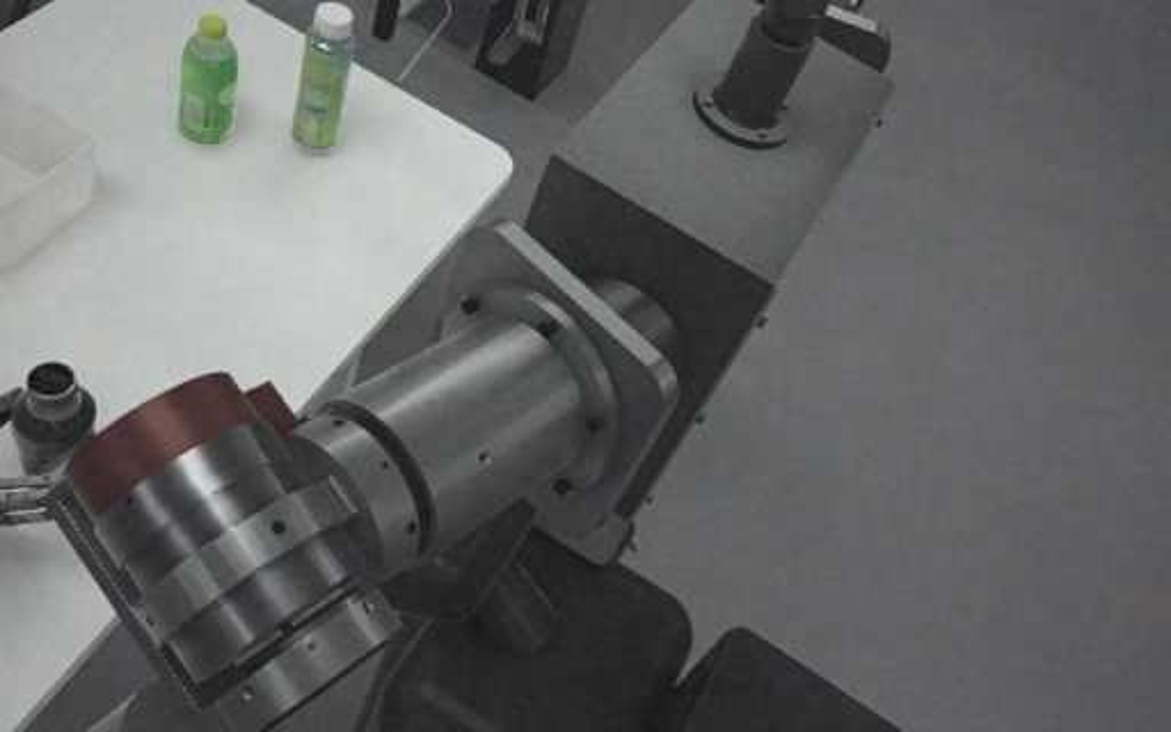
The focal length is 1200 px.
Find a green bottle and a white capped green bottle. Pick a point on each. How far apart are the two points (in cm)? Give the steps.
Green bottle: pixel (216, 90), depth ≈ 132.1 cm
White capped green bottle: pixel (319, 108), depth ≈ 137.5 cm
Difference in the image plane ≈ 10.2 cm
Depth difference = 137.5 − 132.1 = 5.4 cm
Distance = √(difference in the image plane² + depth difference²) = √(10.2² + 5.4²) = 11.5 cm
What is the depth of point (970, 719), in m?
2.171
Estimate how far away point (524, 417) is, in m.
0.664
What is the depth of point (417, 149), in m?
1.485
